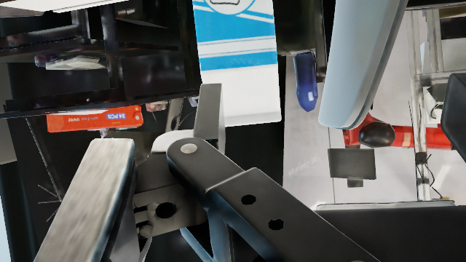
What's the lateral misalignment of the spot at pixel column 218, row 70 relative to the jaws? Use centimetres. Answer: left: 4.2
Exercise: find the lateral displacement from the fingertips to the spot at pixel column 50, row 0. Use centimetres. Answer: left: 18.9
Is the gripper pointing at the spot at pixel column 250, row 44 tightly enough, meaning within 5 centimeters? Answer: Yep
If we only count the gripper's forward direction, how far is the spot at pixel column 50, row 0 from the fingertips? Use centimetres. Answer: 24.4
